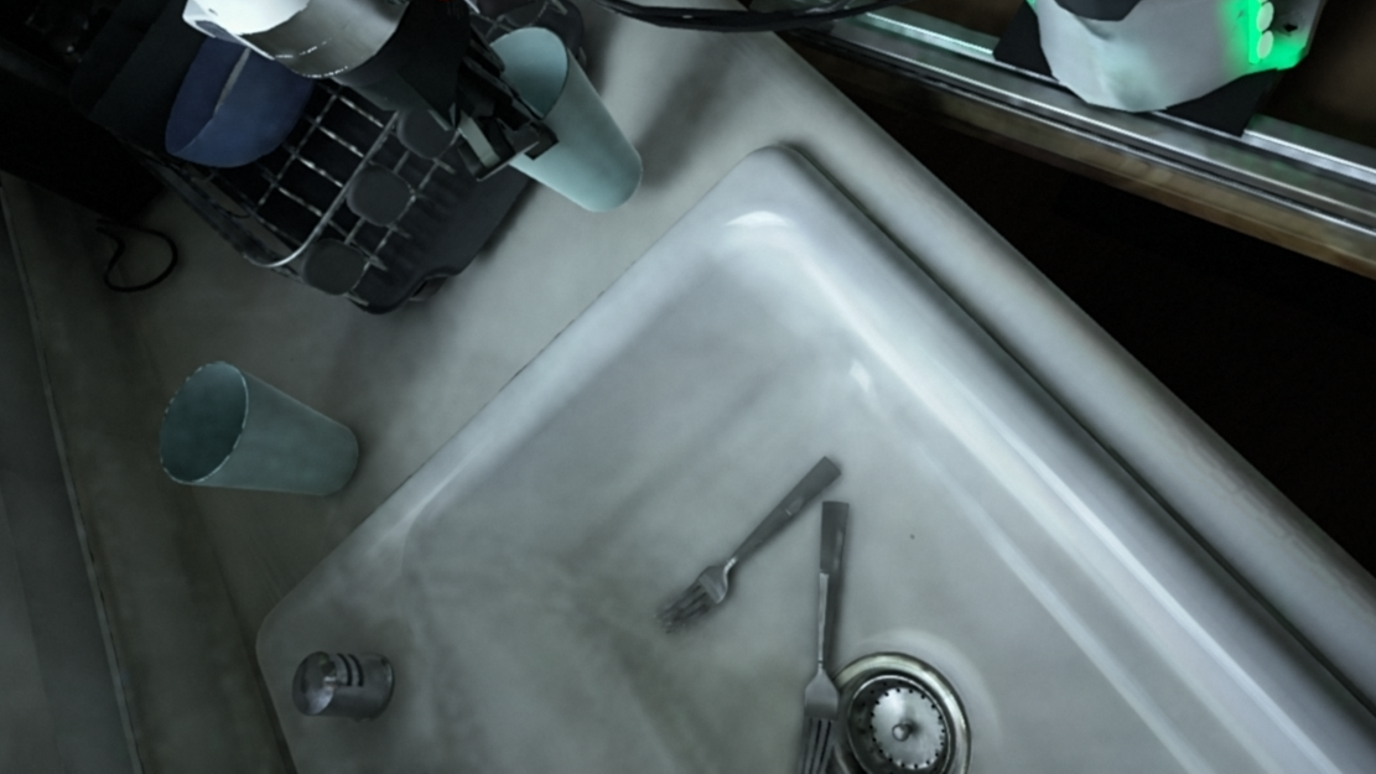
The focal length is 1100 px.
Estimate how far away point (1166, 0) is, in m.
0.61
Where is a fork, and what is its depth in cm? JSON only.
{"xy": [808, 487], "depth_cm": 86.4}
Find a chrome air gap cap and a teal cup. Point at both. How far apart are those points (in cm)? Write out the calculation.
Chrome air gap cap: at (353, 697), depth ≈ 73.2 cm
Teal cup: at (276, 451), depth ≈ 78.4 cm
Offset in the image plane ≈ 17.1 cm
Depth offset = 78.4 − 73.2 = 5.2 cm
Distance = √(offset in the image plane² + depth offset²) = √(17.1² + 5.2²) = 17.9 cm
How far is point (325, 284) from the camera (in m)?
0.79
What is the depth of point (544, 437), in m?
0.80
